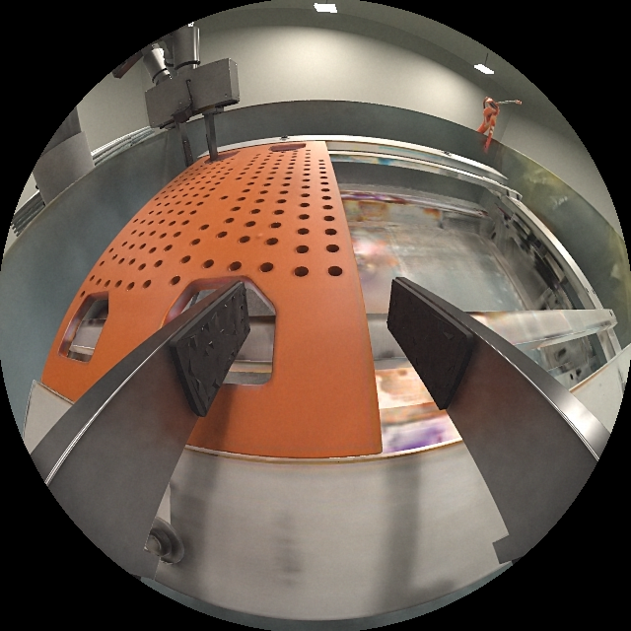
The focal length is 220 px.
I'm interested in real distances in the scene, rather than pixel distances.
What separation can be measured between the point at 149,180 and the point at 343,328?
584 mm

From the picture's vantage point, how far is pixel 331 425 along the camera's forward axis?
69 mm

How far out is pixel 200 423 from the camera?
68 millimetres

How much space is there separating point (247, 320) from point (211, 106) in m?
0.38

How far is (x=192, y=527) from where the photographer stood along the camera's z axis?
4.2cm

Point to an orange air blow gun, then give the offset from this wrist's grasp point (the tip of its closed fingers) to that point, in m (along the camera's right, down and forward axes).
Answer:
(488,141), offset (0.503, -0.503, 0.258)

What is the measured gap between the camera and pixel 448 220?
40.6cm

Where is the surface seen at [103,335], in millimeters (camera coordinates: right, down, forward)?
(-131, 12, 90)

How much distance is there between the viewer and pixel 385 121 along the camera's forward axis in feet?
1.25

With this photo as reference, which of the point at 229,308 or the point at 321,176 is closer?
the point at 229,308

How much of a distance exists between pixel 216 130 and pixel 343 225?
0.56m

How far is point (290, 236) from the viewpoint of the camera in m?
0.13

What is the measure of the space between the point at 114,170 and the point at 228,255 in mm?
438

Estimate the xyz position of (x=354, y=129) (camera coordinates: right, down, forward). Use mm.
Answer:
(98, -470, 409)

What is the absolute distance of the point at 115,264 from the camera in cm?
12.9

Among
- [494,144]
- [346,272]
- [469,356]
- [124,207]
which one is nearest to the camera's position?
[469,356]

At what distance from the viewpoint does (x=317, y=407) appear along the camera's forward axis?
0.07 metres

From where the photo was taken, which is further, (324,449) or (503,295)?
(503,295)

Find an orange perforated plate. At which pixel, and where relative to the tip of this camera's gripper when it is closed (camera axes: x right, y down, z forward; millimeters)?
[153, 262], offset (-117, -33, 34)
